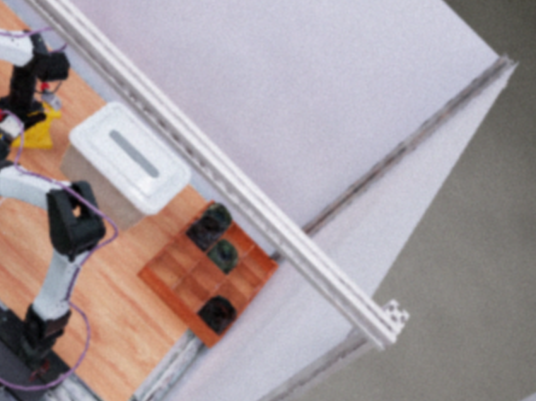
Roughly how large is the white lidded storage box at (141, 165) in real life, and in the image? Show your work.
Physical size ≈ 29.2 cm
Edge pixels: (91, 116), (173, 197)
Size in the image = √((173 − 91)² + (197 − 116)²) = 115 px
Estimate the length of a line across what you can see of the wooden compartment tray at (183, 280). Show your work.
Physical size ≈ 26.8 cm
Edge pixels: (174, 237), (245, 308)
Size in the image = √((245 − 174)² + (308 − 237)²) = 100 px
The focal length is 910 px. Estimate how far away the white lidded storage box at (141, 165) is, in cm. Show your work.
Distance = focal length × physical size / size in the image = 910 × 29.2 / 115 = 231.1 cm
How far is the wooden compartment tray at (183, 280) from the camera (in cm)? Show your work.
Distance = focal length × physical size / size in the image = 910 × 26.8 / 100 = 243.9 cm
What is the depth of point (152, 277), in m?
2.27
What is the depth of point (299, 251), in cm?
114.3
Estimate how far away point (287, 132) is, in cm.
238.4
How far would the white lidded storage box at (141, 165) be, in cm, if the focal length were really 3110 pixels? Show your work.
Distance = focal length × physical size / size in the image = 3110 × 29.2 / 115 = 789.7 cm
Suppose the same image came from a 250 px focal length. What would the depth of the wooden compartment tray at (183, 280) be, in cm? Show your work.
Distance = focal length × physical size / size in the image = 250 × 26.8 / 100 = 67.0 cm
